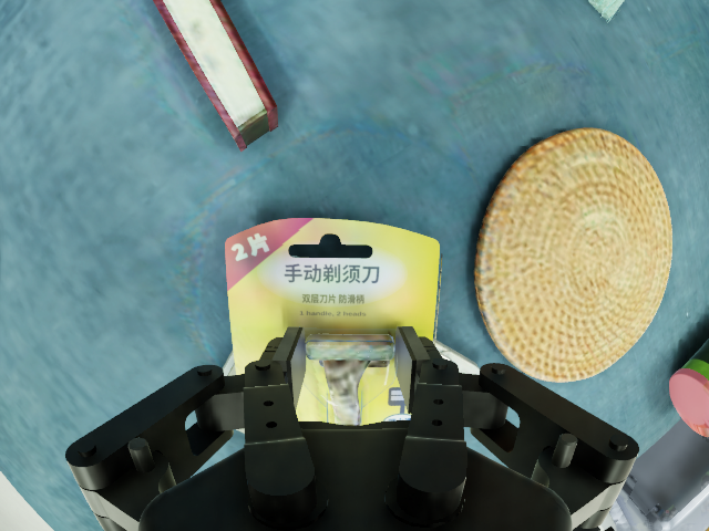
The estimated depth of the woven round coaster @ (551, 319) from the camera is 18.6cm.
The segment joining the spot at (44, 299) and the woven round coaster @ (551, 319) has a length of 33.3cm.
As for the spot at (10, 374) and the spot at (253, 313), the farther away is the spot at (10, 374).
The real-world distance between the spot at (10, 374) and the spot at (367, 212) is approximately 32.7cm.
